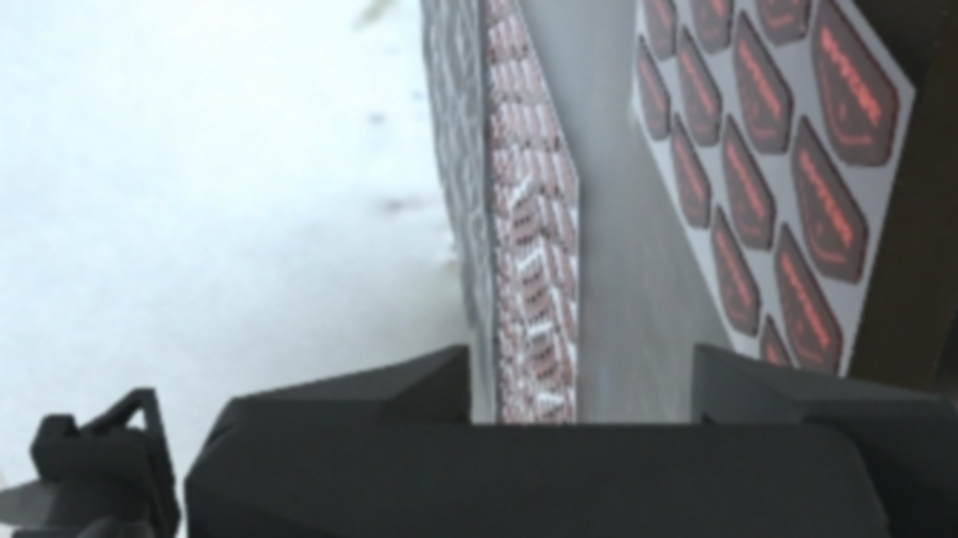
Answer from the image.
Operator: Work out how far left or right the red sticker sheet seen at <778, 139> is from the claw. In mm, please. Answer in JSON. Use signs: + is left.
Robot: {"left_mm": -43}
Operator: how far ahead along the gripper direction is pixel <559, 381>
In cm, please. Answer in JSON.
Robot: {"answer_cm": 38.3}
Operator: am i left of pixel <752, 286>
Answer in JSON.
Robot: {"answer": true}
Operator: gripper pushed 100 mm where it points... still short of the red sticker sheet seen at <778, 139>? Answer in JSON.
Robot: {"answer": false}
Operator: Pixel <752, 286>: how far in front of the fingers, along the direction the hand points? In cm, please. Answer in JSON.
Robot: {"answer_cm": 8.0}
